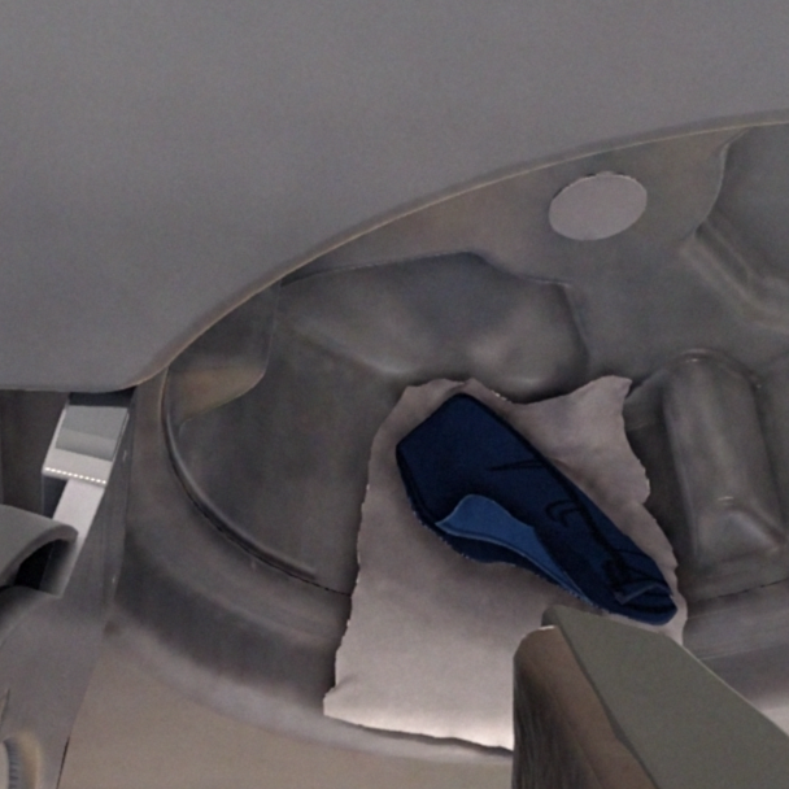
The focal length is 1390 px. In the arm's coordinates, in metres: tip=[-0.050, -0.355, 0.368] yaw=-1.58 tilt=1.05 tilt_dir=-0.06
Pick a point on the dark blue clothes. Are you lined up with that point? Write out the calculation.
Dark blue clothes: pixel (493, 474)
Going straight down, the gripper lands: below the picture
Gap right in the picture ≈ 0.126 m
Gap up in the picture ≈ 0.202 m
Picture right, in the arm's axes = (cos(yaw), sin(yaw)) = (cos(-1.58), sin(-1.58)) = (-0.009, -1.000)
Picture up, in the arm's axes = (-sin(yaw), cos(yaw)) = (1.000, -0.009)
Move = gap right · picture right + gap up · picture up = 0.126 · (-0.009, -1.000) + 0.202 · (1.000, -0.009) = (0.201, -0.128) m
Target = tip + move = (-0.050, -0.355) + (0.201, -0.128) = (0.151, -0.483) m
Distance to move = √(0.201² + (-0.128)²) = 0.238 m
Lined up (within 0.02 m)? 0.238 ≥ 0.02, so no
